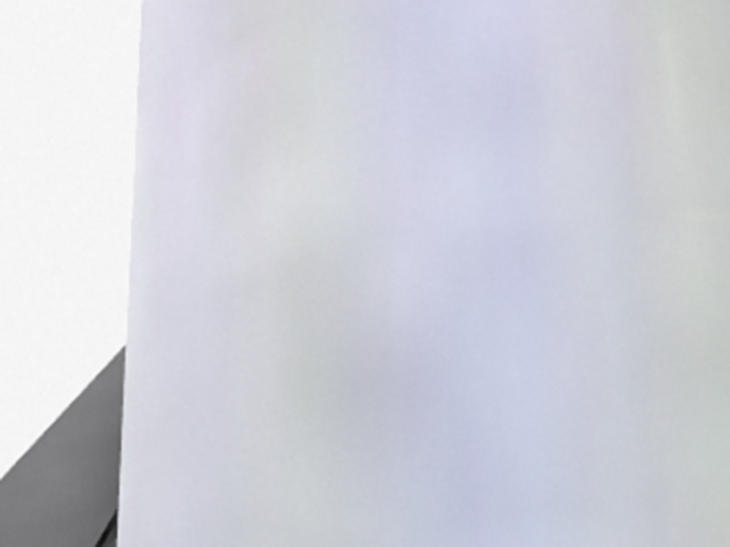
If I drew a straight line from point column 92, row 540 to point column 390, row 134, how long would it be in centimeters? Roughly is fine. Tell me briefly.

I get 3 cm.

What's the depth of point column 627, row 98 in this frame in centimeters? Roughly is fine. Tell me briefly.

Close to 2 cm.

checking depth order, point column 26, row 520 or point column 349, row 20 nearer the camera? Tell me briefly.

Point column 349, row 20 is closer.

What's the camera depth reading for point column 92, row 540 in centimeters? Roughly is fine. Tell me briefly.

Close to 5 cm.

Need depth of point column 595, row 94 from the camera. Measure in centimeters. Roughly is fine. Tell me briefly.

About 2 cm.

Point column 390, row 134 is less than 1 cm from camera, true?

no

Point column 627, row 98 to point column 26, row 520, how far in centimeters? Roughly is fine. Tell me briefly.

Approximately 3 cm.

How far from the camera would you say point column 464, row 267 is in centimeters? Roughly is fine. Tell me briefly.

It's 2 cm away.

